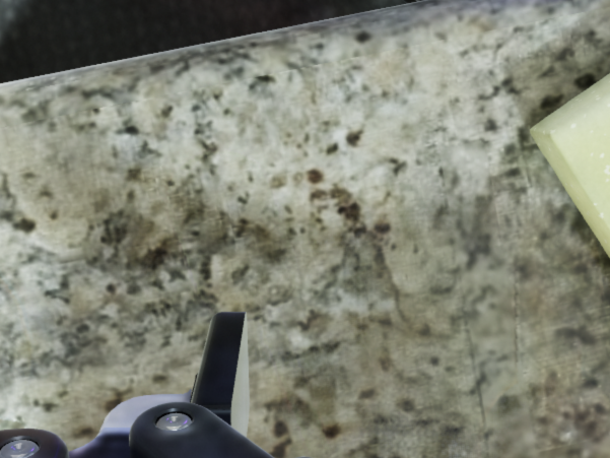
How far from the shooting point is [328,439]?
289 mm

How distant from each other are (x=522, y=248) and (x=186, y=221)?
0.375 feet

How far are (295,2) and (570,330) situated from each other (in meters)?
0.993

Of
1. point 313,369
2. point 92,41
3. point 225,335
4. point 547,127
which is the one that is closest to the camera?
point 225,335

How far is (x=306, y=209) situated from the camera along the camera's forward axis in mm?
274

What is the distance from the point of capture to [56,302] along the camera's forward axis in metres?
0.274

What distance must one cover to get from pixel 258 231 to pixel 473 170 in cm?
7.5

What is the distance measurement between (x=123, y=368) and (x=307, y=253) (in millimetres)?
74

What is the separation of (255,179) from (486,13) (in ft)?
0.306

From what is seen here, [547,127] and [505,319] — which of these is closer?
[547,127]

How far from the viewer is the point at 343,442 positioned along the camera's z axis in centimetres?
29.0

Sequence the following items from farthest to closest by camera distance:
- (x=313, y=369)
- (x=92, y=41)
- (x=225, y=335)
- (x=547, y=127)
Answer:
1. (x=92, y=41)
2. (x=313, y=369)
3. (x=547, y=127)
4. (x=225, y=335)

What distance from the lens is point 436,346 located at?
0.285m

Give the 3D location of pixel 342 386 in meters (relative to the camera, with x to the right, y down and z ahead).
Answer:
(0.013, 0.055, 0.286)

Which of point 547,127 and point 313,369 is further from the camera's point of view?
point 313,369

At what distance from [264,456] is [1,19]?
3.972 ft

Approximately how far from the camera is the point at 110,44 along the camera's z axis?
47.16 inches

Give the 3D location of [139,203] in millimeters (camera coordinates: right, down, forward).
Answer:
(-54, -8, 270)

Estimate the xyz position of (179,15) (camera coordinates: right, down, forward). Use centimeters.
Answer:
(-18.5, -31.3, 119.6)

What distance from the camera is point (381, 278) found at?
0.917 feet

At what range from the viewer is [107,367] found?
11.01 inches

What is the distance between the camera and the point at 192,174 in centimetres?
26.9
